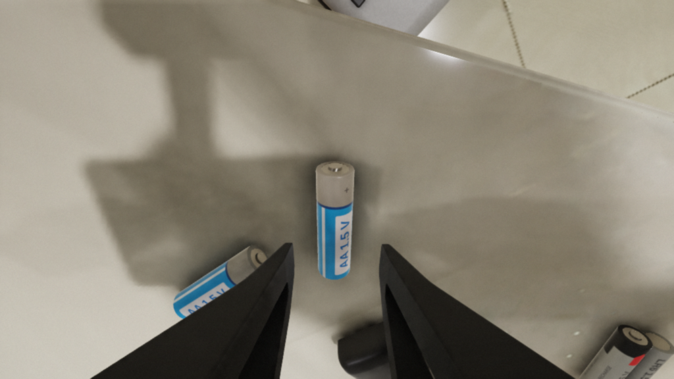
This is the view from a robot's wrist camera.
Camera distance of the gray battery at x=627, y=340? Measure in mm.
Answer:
152 mm.
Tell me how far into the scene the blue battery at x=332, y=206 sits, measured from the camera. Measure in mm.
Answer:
108 mm.
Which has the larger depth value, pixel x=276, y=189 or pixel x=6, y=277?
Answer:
Pixel x=6, y=277.
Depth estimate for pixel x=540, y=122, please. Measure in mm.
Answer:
107 mm.
